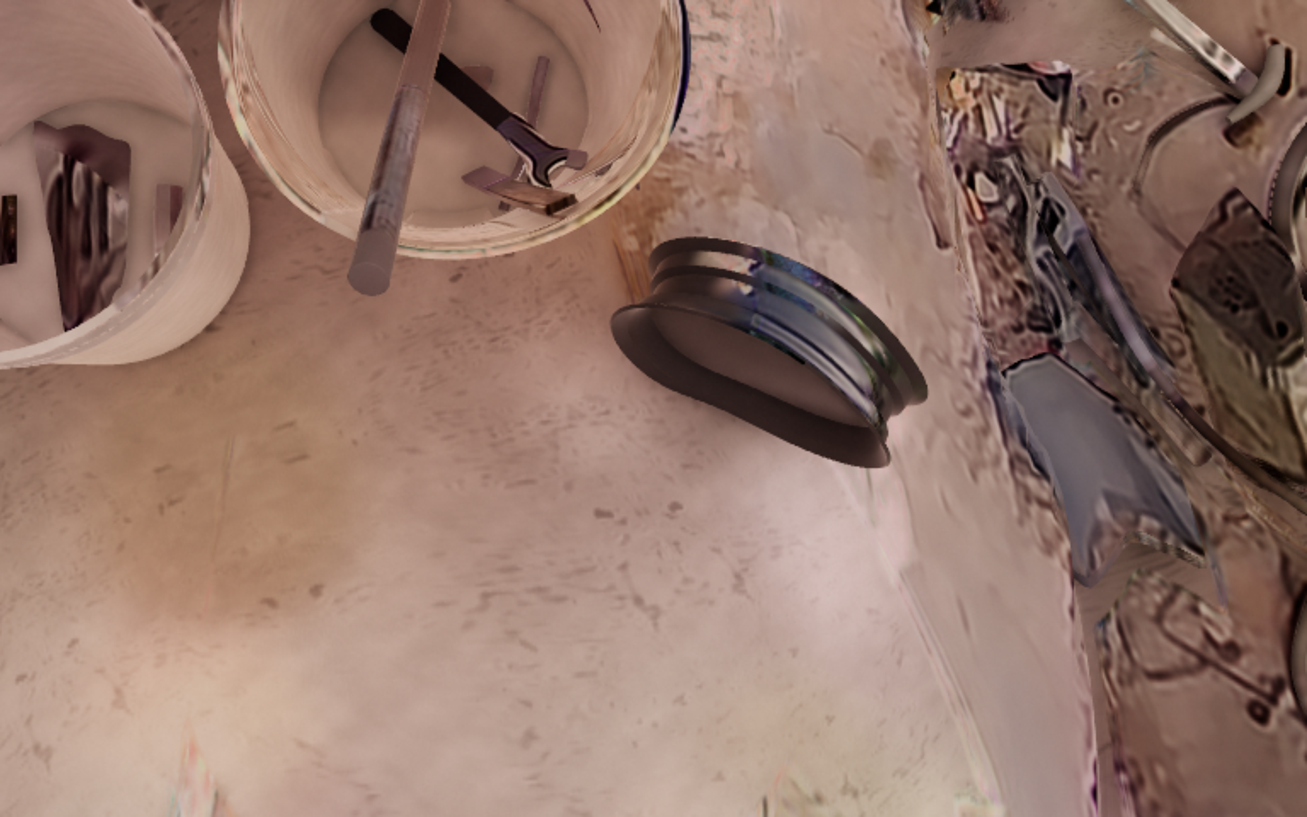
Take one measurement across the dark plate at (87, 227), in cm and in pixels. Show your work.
True span ≈ 7.0 cm
Edge pixels: (47, 226), (127, 216)
Apparent span = sqrt((127 - 47)^2 + (226 - 216)^2) = 81 px
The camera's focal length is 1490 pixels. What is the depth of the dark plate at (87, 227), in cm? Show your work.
Distance from the camera = focal length * true span / apparent span = 1490 * 7.0 / 81 = 128.8 cm
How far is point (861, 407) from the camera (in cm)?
116.5
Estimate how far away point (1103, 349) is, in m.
1.643
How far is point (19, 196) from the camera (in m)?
1.324
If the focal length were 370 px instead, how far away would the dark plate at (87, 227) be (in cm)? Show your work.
Distance from the camera = focal length * true span / apparent span = 370 * 7.0 / 81 = 32.0 cm
